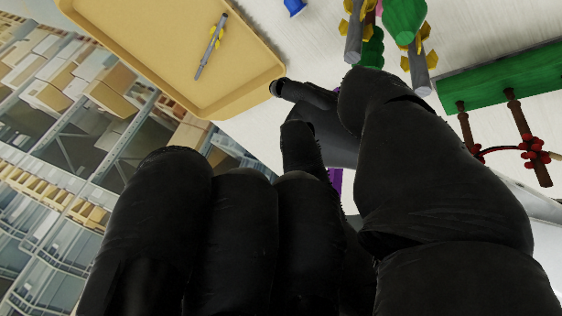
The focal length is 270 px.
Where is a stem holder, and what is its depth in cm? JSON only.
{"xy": [545, 66], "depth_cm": 34.6}
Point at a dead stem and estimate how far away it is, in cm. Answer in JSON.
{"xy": [422, 78], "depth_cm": 18.0}
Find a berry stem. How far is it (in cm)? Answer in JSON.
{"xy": [469, 136], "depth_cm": 37.6}
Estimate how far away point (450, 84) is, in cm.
42.1
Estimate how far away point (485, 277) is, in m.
0.035
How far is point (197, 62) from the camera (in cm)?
56.1
